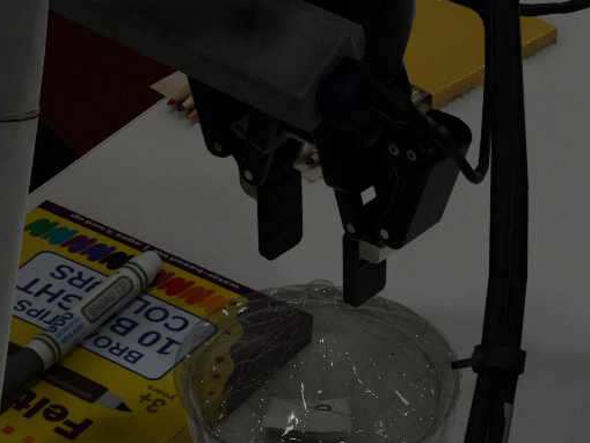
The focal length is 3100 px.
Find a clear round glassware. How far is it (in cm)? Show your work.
Position in the image: (268, 372)
Endpoints: (184, 338), (448, 416)
Size in the image = sqrt((448 - 184)**2 + (416 - 338)**2) = 275 px
Real size ~ 12.4 cm
Depth = focal length * real size / size in the image = 3100 * 12.4 / 275 = 139.8 cm
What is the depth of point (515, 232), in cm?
62.7
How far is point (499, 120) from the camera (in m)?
0.630
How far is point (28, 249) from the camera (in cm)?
149.0
